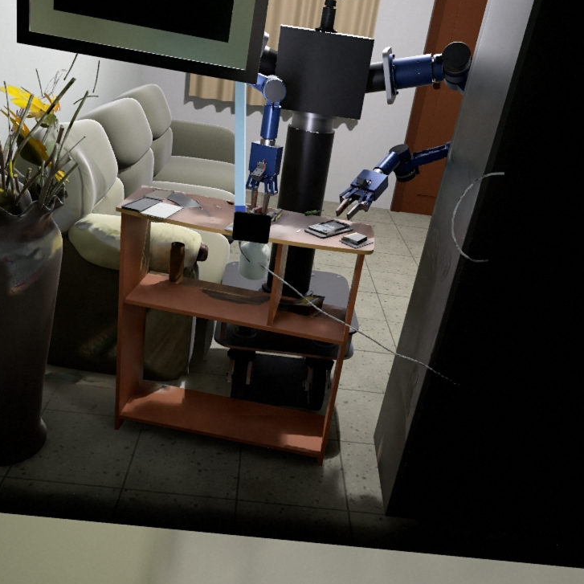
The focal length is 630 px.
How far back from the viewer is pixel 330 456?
2.075 metres

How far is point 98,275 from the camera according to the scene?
2.121 meters

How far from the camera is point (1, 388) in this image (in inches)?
67.24

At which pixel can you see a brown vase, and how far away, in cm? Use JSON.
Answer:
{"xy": [6, 292], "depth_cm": 156.1}

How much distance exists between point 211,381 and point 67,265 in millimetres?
678

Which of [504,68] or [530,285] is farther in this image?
[530,285]

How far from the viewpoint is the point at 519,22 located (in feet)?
4.486

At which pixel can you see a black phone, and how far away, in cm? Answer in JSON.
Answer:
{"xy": [328, 225], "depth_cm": 180.4}

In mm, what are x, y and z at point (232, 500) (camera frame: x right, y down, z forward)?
(-173, 606, 1827)

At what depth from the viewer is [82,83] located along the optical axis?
3.102 m

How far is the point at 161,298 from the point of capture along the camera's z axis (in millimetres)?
1886

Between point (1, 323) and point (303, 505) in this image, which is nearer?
point (1, 323)

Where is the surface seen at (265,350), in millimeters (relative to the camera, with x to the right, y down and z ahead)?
(-89, 196, 2101)

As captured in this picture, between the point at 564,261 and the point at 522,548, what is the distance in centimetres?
86.5

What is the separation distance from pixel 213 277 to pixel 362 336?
86.2 centimetres

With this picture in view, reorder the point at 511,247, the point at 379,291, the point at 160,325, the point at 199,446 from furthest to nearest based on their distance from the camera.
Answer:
the point at 379,291 > the point at 160,325 > the point at 199,446 > the point at 511,247

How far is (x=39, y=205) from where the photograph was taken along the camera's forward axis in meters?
1.524

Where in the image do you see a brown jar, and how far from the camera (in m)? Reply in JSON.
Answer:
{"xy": [177, 277], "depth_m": 1.998}

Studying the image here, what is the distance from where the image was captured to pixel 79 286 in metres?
2.139

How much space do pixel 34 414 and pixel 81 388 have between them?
371mm

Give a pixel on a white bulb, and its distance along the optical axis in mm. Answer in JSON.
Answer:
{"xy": [248, 249], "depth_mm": 1496}

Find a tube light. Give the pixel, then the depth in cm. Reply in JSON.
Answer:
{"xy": [240, 136], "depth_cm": 139.5}
